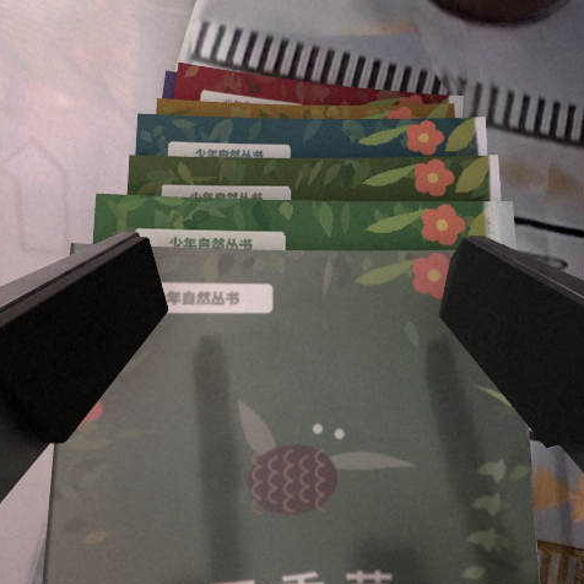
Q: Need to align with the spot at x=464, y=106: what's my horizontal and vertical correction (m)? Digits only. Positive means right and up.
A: (0.112, 0.055)
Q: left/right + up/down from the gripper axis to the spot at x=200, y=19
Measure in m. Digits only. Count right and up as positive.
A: (-0.067, 0.106)
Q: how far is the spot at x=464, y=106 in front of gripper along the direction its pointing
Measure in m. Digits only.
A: 0.152
